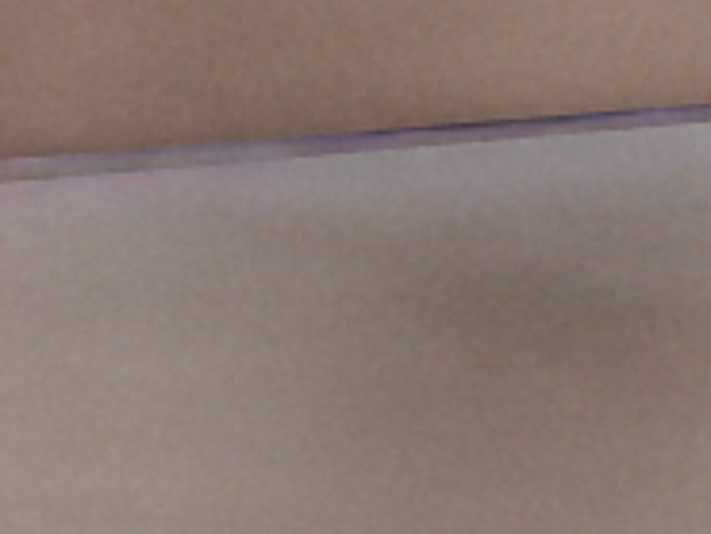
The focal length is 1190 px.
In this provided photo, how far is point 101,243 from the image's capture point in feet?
0.650

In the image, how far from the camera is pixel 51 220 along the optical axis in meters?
0.199

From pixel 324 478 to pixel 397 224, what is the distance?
43mm

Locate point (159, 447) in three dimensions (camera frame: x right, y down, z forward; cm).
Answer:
(-3.0, 2.8, 19.1)

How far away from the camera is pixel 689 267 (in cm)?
20.2

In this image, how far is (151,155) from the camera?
0.672 ft

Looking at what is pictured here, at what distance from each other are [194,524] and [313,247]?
0.047 m

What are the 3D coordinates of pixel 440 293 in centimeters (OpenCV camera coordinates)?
(1.4, 0.4, 19.9)

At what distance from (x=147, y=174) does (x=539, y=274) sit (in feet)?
0.219

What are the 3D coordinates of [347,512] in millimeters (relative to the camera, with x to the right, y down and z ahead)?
(-1, 39, 190)

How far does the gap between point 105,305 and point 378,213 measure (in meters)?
0.046

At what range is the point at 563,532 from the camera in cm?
19.1

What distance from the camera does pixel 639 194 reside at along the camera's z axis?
204 millimetres

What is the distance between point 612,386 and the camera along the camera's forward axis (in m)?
0.197

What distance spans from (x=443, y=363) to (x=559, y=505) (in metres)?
0.030

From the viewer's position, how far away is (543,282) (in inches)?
7.88

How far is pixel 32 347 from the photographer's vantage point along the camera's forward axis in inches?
7.64
